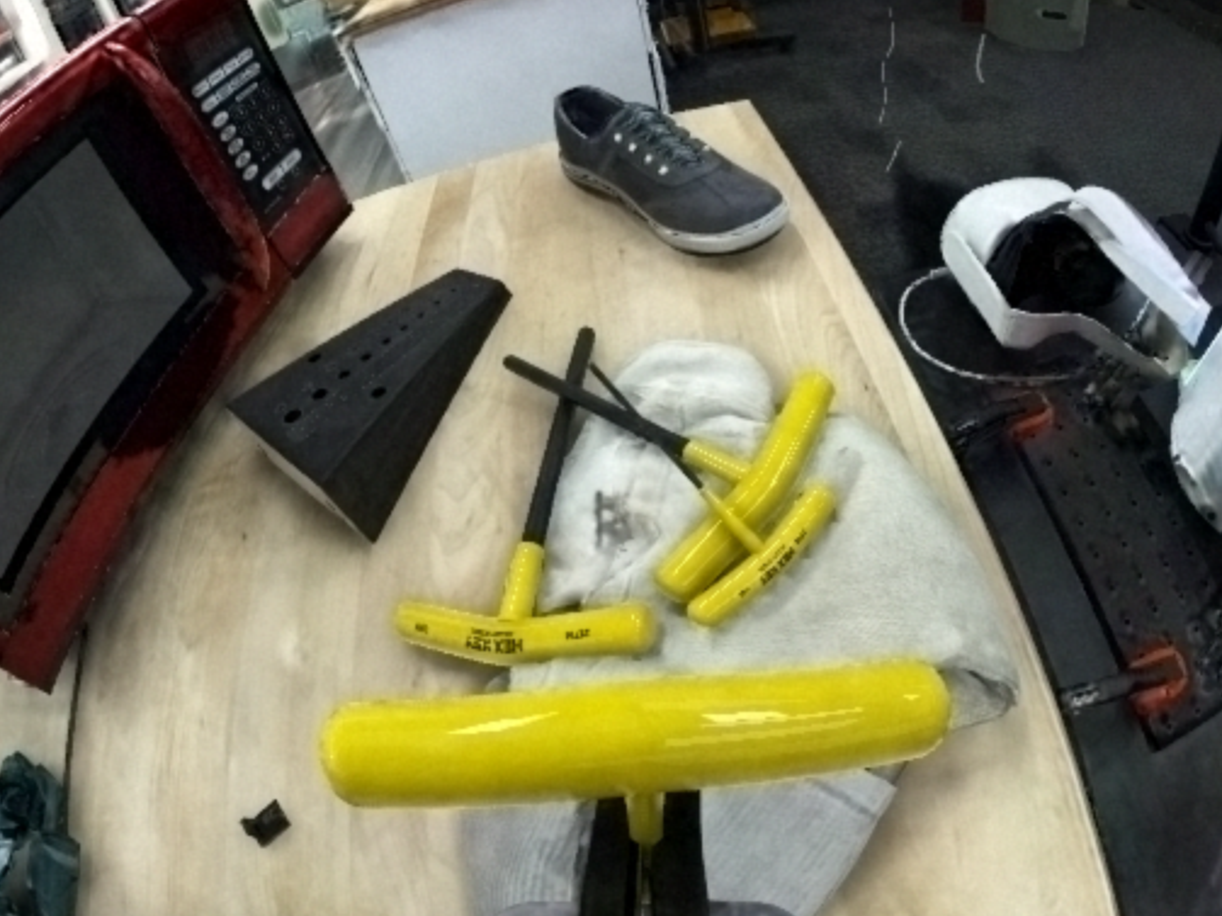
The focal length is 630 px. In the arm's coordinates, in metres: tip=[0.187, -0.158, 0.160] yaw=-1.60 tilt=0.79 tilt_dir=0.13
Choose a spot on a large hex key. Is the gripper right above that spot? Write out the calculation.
Large hex key: pixel (773, 484)
Where the gripper would land: (715, 823)
Error right in the image ≈ 0.031 m
Error up in the image ≈ 0.138 m
Image right, in the arm's axes = (cos(yaw), sin(yaw)) = (cos(-1.60), sin(-1.60)) = (-0.029, -1.000)
Image up, in the arm's axes = (-sin(yaw), cos(yaw)) = (1.000, -0.029)
Move = error right · image right + error up · image up = 0.031 · (-0.029, -1.000) + 0.138 · (1.000, -0.029) = (0.137, -0.035) m
Goal = tip + move = (0.187, -0.158) + (0.137, -0.035) = (0.324, -0.193) m
Distance to move = √(0.137² + (-0.035)²) = 0.141 m
Lined up (within 0.02 m)? 0.141 ≥ 0.02, so no
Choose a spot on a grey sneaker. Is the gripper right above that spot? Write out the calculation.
Grey sneaker: pixel (681, 207)
Where the gripper would land: (715, 823)
Error right in the image ≈ -0.004 m
Error up in the image ≈ 0.355 m
Image right, in the arm's axes = (cos(yaw), sin(yaw)) = (cos(-1.60), sin(-1.60)) = (-0.029, -1.000)
Image up, in the arm's axes = (-sin(yaw), cos(yaw)) = (1.000, -0.029)
Move = error right · image right + error up · image up = -0.004 · (-0.029, -1.000) + 0.355 · (1.000, -0.029) = (0.355, -0.006) m
Goal = tip + move = (0.187, -0.158) + (0.355, -0.006) = (0.542, -0.164) m
Distance to move = √(0.355² + (-0.006)²) = 0.355 m
Lined up (within 0.02 m)? 0.355 ≥ 0.02, so no
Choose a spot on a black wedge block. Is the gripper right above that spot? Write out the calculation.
Black wedge block: pixel (365, 387)
Where the gripper would land: (715, 823)
Error right in the image ≈ -0.197 m
Error up in the image ≈ 0.222 m
Image right, in the arm's axes = (cos(yaw), sin(yaw)) = (cos(-1.60), sin(-1.60)) = (-0.029, -1.000)
Image up, in the arm's axes = (-sin(yaw), cos(yaw)) = (1.000, -0.029)
Move = error right · image right + error up · image up = -0.197 · (-0.029, -1.000) + 0.222 · (1.000, -0.029) = (0.228, 0.191) m
Goal = tip + move = (0.187, -0.158) + (0.228, 0.191) = (0.415, 0.033) m
Distance to move = √(0.228² + 0.191²) = 0.297 m
Lined up (within 0.02 m)? 0.297 ≥ 0.02, so no
